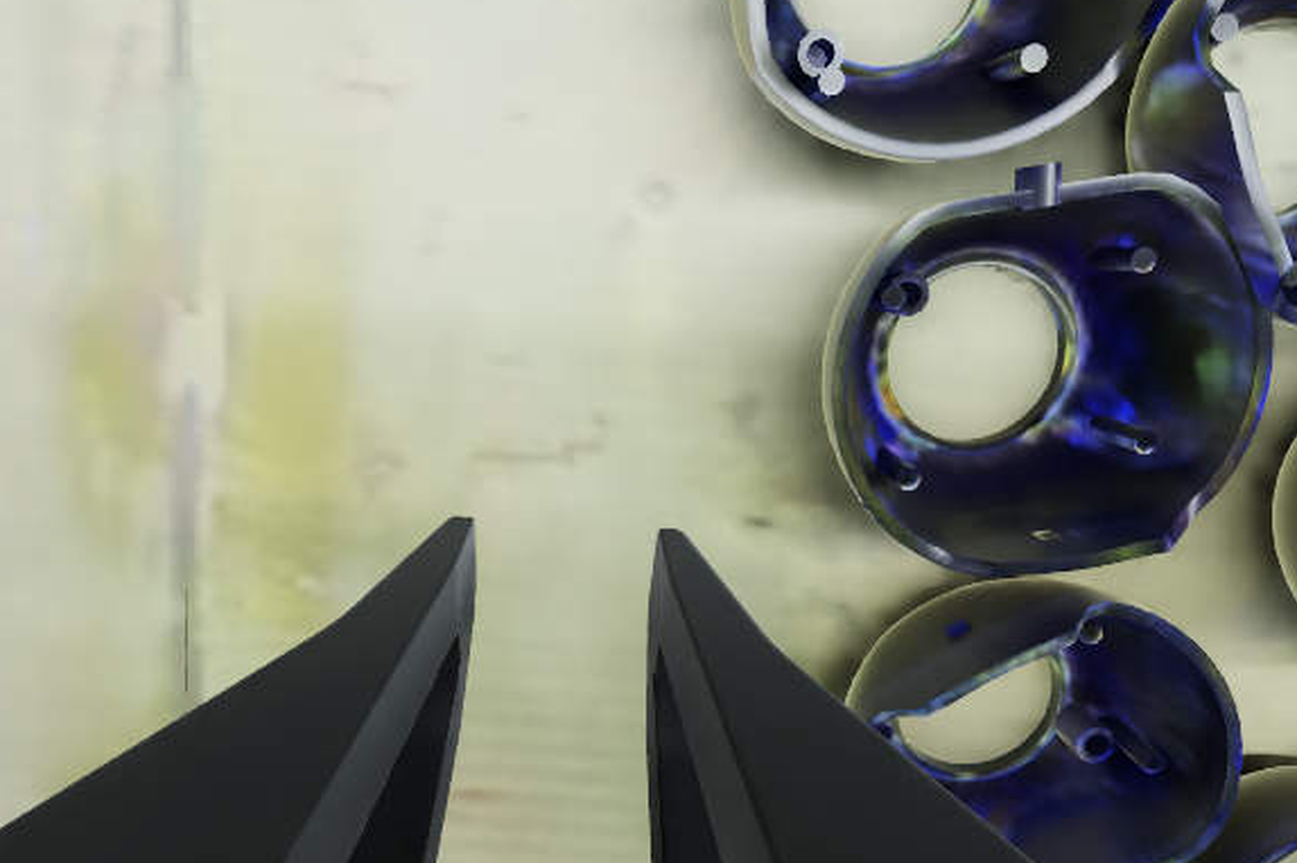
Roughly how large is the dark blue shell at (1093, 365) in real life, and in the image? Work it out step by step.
Physical size ≈ 6.8 cm
Opposite edges: (822, 385), (1272, 352)
Size in pixels = √((1272 − 822)² + (385 − 352)²) = 451 px
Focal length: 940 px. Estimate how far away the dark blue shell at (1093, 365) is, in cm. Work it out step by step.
Depth = focal length × physical size ÷ size in pixels = 940 × 6.8 ÷ 451 = 14.2 cm
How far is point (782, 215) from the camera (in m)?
0.169
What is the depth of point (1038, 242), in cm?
16.5
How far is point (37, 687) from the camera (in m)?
0.191
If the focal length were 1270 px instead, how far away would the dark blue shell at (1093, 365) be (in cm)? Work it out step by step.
Depth = focal length × physical size ÷ size in pixels = 1270 × 6.8 ÷ 451 = 19.1 cm
